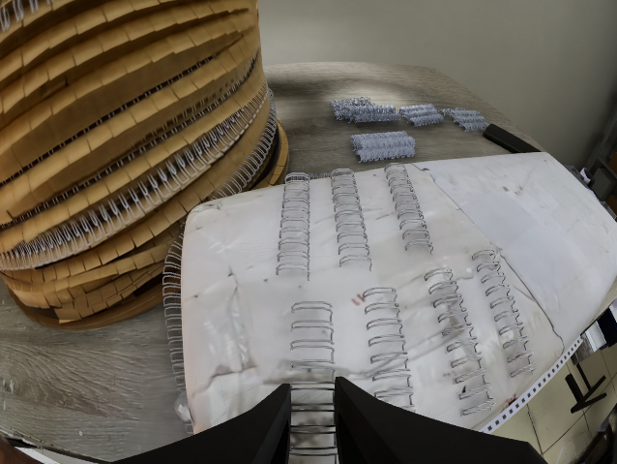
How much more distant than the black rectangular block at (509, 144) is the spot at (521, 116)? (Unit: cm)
From the camera, the spot at (521, 116) is more distant than the black rectangular block at (509, 144) by 86.6cm.
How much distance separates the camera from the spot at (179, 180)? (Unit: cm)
Relative to the camera, the spot at (179, 180) sits at a depth of 18.8cm.
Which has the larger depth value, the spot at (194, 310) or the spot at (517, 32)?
Between the spot at (194, 310) and the spot at (517, 32), the one lying at greater depth is the spot at (517, 32).
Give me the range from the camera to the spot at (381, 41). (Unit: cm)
The spot at (381, 41) sits 87.7cm from the camera.
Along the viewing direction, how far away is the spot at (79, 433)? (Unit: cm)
The spot at (79, 433) appears at a camera distance of 12.1cm.
